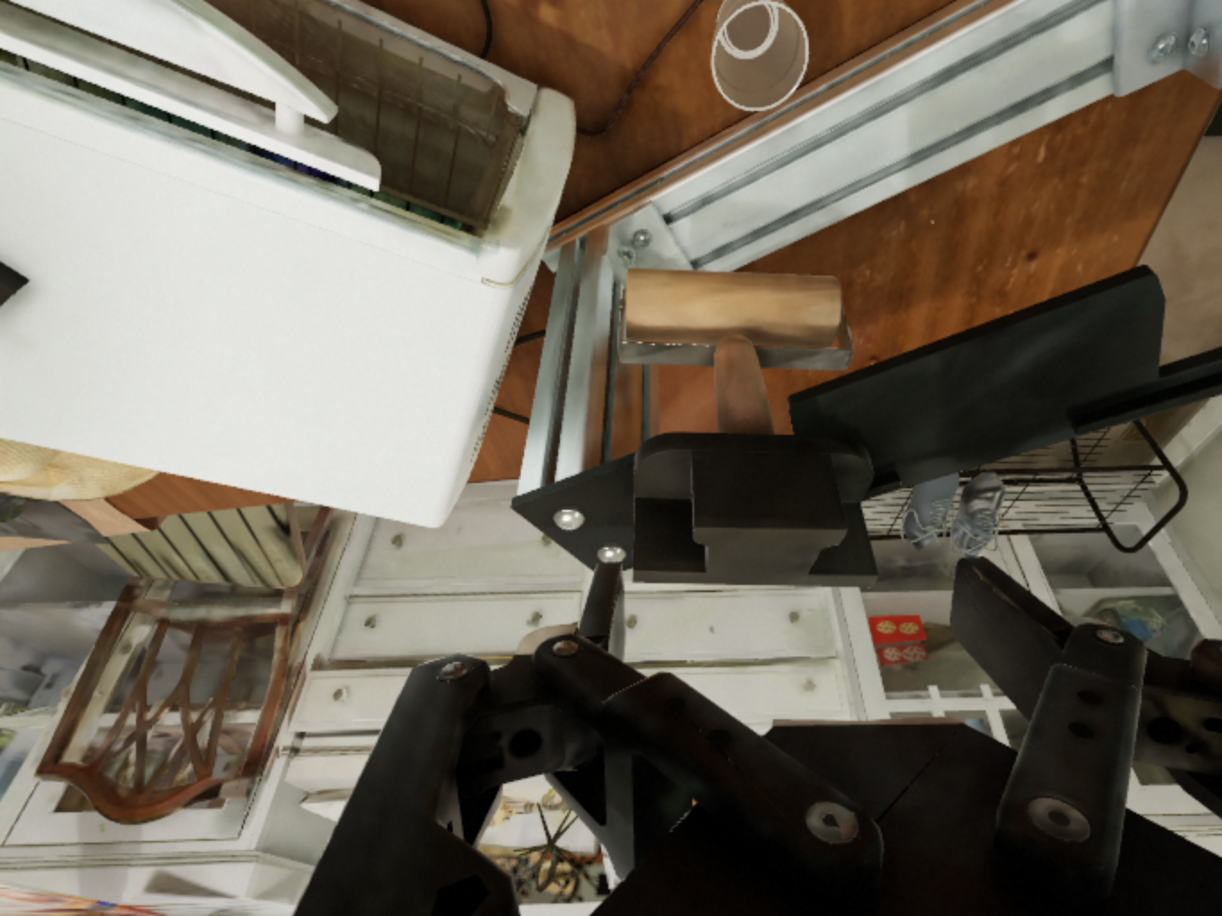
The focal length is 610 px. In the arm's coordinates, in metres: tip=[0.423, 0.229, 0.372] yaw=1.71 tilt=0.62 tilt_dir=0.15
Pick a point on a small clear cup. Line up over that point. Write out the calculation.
Small clear cup: pixel (743, 38)
Going straight down, the gripper lands at: (707, 89)
Offset right in the image ≈ 0.020 m
Offset up in the image ≈ 0.028 m
Image right, in the arm's axes = (cos(yaw), sin(yaw)) = (cos(1.71), sin(1.71)) = (-0.139, 0.990)
Image up, in the arm's axes = (-sin(yaw), cos(yaw)) = (-0.990, -0.139)
Move = offset right × image right + offset up × image up = 0.020 × (-0.139, 0.990) + 0.028 × (-0.990, -0.139) = (-0.031, 0.016) m
Goal = tip + move = (0.423, 0.229) + (-0.031, 0.016) = (0.392, 0.245) m
Length of the move = √((-0.031)² + 0.016²) = 0.035 m
Lined up already (within 0.02 m)? 0.035 ≥ 0.02, so no
